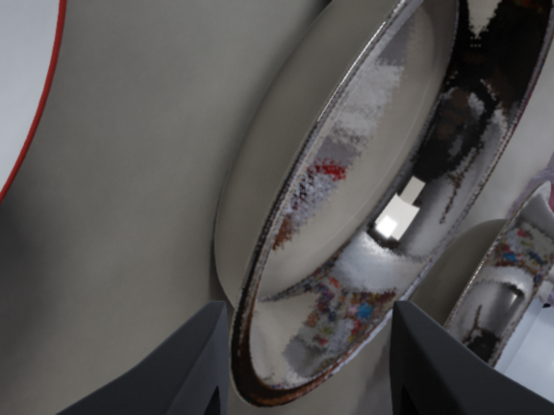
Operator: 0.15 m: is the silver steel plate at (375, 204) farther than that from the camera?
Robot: yes
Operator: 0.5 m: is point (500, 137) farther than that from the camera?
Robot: no
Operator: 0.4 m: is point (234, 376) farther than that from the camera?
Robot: no
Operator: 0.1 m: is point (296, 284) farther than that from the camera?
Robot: yes
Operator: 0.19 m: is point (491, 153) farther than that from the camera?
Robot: yes
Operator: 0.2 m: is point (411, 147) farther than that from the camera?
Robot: yes
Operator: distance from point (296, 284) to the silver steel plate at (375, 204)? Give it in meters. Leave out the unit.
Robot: 0.047
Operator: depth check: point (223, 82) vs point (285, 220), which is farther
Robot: point (285, 220)
